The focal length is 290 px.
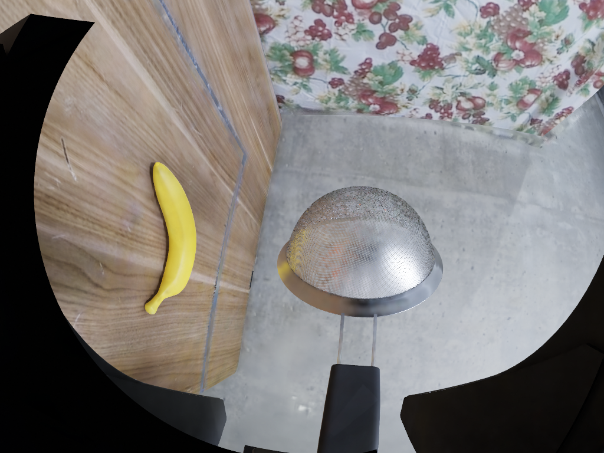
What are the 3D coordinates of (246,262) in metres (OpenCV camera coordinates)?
(-0.132, 0.087, 0.685)

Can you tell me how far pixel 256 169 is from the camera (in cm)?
67.8

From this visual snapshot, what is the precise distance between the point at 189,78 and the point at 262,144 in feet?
1.216

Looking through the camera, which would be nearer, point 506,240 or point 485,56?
point 485,56

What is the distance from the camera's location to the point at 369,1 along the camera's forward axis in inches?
17.07

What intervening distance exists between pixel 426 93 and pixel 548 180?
57.6cm

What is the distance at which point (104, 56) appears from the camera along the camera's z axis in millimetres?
183

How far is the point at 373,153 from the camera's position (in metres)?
0.824

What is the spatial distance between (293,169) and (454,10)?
0.591 metres

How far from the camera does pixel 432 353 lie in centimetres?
65.1

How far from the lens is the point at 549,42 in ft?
1.213

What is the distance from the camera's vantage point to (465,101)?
0.666 metres

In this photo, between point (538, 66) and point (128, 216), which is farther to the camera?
point (538, 66)

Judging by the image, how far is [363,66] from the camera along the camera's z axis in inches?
24.53

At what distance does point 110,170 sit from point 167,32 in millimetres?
175

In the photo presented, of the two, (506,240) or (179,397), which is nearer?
(179,397)

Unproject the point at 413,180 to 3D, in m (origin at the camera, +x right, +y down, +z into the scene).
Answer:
(0.321, -0.132, 0.790)
